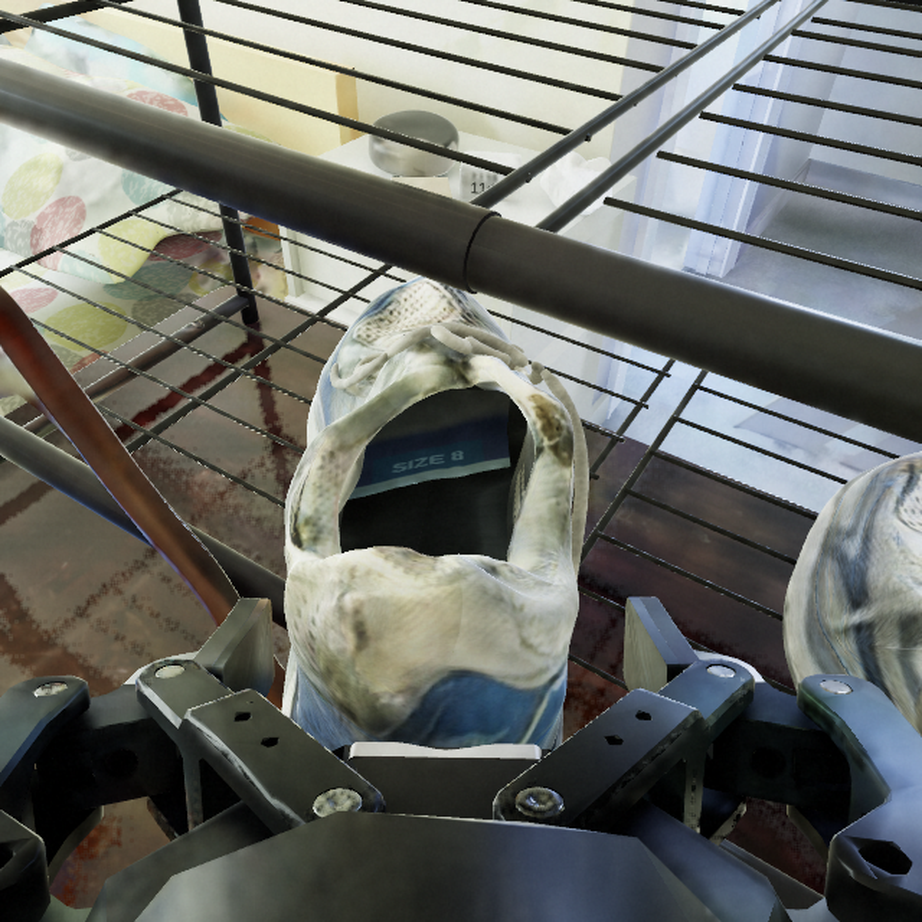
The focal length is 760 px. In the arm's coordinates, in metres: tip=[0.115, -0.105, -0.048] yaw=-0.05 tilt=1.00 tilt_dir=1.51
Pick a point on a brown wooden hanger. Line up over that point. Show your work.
Brown wooden hanger: at (22, 352)
Where the gripper would land: (450, 670)
Error right in the picture ≈ -0.144 m
Error up in the picture ≈ 0.094 m
Picture right, in the arm's axes = (cos(yaw), sin(yaw)) = (cos(-0.05), sin(-0.05)) = (0.999, -0.050)
Picture up, in the arm's axes = (-sin(yaw), cos(yaw)) = (0.050, 0.999)
Move = error right × picture right + error up × picture up = -0.144 × (0.999, -0.050) + 0.094 × (0.050, 0.999) = (-0.139, 0.101) m
Target = tip + move = (0.115, -0.105) + (-0.139, 0.101) = (-0.024, -0.004) m
Length of the move = √((-0.139)² + 0.101²) = 0.172 m
Lined up already (within 0.02 m)? 0.172 ≥ 0.02, so no
